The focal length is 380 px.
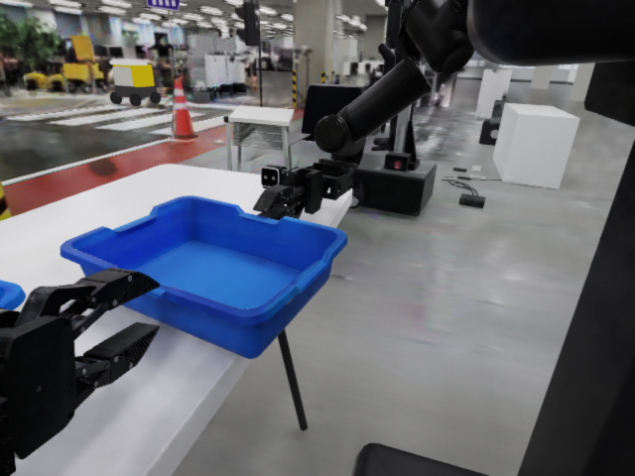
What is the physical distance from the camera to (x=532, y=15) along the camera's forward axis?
0.215 meters

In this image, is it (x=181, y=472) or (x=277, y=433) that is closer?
(x=181, y=472)

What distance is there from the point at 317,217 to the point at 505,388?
1.071 metres

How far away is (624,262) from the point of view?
0.335 m

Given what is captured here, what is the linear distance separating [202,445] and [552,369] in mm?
1304

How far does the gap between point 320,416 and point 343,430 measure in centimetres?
9.0

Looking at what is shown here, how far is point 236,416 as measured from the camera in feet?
4.090

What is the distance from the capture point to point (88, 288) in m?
0.291

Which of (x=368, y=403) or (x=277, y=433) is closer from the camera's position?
(x=277, y=433)

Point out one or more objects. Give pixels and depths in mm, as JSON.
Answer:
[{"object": "blue bin", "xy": [236, 299], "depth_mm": 525}, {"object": "table", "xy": [248, 118], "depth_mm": 2136}]

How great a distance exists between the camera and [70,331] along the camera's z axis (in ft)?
0.840

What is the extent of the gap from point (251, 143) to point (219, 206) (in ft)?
5.429

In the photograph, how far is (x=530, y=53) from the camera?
0.233m

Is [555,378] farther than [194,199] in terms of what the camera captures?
No

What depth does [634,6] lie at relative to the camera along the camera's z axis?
7.87 inches

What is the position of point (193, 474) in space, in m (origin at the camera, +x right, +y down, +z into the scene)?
(-0.344, 0.659, 1.071)

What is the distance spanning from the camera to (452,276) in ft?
6.967

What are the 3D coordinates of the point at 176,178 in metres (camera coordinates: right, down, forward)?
(-0.384, -0.163, 1.044)
